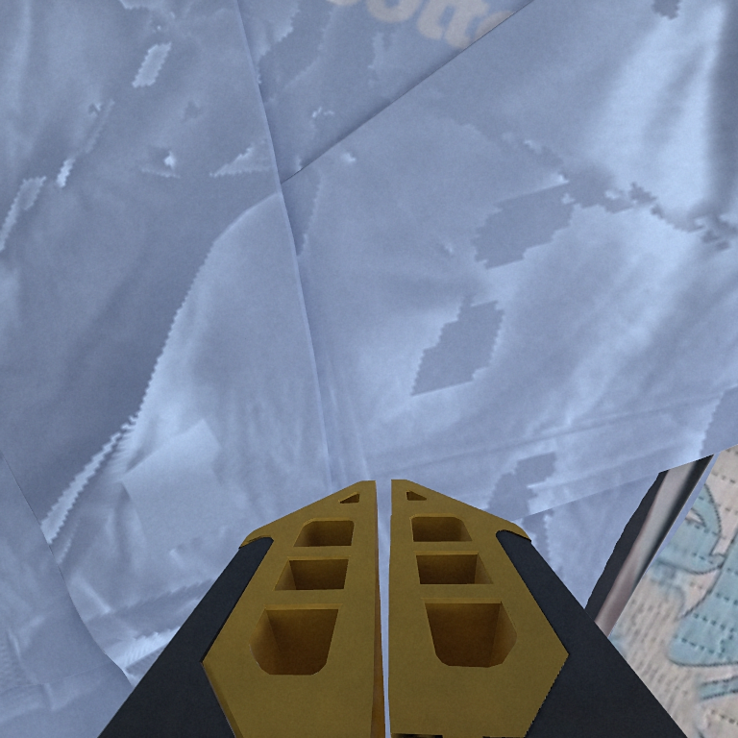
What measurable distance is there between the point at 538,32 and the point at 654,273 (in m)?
0.108

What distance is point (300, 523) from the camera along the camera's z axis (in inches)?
2.71

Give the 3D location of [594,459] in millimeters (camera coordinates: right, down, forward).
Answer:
(90, 36, 132)

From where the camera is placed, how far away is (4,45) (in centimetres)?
14.6

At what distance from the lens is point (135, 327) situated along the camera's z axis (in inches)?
5.45

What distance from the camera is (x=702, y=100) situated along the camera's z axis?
0.121 m

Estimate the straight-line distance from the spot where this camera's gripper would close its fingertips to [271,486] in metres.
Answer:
0.061

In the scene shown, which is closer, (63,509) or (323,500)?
(323,500)

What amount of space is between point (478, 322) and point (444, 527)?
8.7 cm

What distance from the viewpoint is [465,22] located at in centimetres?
14.0

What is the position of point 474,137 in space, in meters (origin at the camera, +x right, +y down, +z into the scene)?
(0.043, -0.094, 0.135)

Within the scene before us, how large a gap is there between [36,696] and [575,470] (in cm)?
25.6

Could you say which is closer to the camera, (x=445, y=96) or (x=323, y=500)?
(x=323, y=500)

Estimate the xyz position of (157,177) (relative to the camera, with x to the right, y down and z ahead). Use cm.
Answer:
(-9.1, -8.2, 14.1)

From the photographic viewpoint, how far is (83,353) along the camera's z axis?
140 millimetres

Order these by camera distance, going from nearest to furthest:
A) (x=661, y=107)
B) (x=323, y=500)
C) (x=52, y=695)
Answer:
(x=323, y=500) < (x=661, y=107) < (x=52, y=695)

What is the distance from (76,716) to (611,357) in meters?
0.277

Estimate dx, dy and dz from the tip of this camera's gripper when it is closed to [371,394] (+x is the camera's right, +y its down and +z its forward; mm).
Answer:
(-3, -24, 43)

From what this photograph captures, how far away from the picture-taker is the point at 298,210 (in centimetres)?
13.9

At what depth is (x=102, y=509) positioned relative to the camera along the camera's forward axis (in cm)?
13.7

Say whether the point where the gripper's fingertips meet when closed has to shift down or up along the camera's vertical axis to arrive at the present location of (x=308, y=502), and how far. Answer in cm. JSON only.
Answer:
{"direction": "down", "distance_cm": 1.9}

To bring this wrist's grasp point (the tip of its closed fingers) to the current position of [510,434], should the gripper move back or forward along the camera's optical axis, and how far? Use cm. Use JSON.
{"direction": "forward", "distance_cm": 4.0}

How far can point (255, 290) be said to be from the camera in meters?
0.135

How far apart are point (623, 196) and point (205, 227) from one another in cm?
16.7

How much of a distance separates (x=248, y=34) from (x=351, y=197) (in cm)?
8.9

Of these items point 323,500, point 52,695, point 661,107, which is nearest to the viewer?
point 323,500
